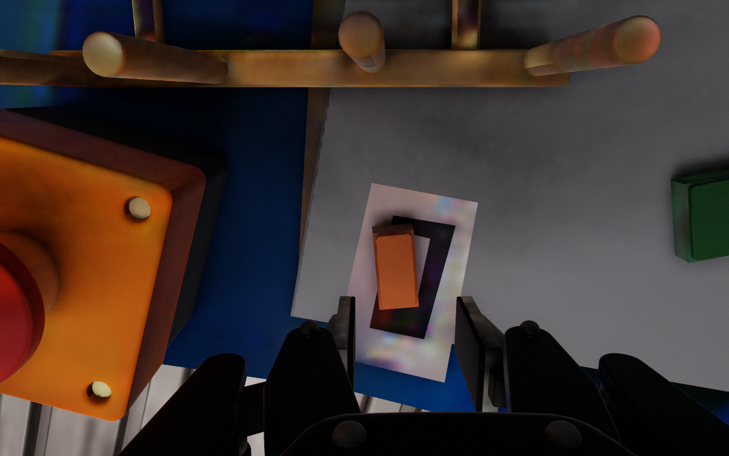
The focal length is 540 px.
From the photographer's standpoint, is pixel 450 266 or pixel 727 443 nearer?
pixel 727 443

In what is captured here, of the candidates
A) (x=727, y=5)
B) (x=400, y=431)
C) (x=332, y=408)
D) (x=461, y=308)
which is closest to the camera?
(x=400, y=431)

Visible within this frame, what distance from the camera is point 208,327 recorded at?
9.10 inches

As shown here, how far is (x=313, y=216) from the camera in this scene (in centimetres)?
21.3

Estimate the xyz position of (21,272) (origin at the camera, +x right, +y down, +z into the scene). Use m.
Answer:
(-0.079, 0.010, 0.125)

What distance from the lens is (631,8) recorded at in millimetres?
194

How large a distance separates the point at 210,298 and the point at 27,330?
0.340 ft

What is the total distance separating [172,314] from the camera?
184 mm

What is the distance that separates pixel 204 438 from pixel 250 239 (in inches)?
5.10

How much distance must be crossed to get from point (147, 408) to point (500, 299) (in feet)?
0.535

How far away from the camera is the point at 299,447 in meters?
0.079

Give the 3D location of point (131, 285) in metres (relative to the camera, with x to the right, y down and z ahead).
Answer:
(-0.065, 0.016, 0.150)

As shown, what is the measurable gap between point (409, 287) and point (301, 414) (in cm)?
11.2

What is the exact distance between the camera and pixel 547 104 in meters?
0.203

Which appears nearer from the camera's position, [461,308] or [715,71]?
[461,308]

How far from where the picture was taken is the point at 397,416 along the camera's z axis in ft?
0.279

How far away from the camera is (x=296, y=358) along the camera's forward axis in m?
0.122

